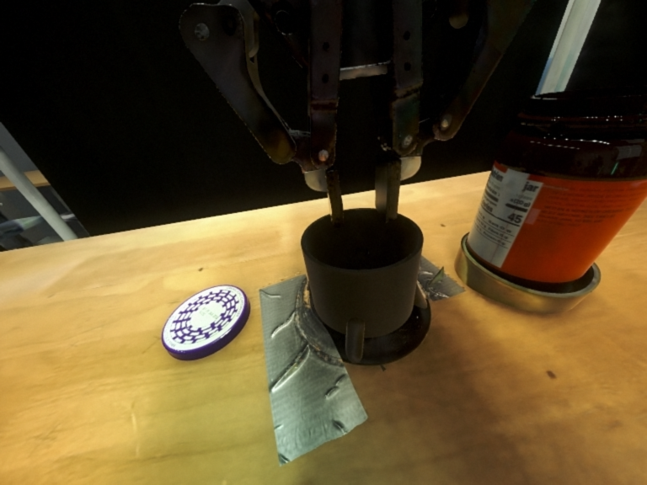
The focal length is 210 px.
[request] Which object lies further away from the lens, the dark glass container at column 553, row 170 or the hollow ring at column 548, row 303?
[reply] the hollow ring
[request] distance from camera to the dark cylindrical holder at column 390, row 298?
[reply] roughly 122 mm
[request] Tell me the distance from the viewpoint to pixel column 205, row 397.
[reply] roughly 129 mm
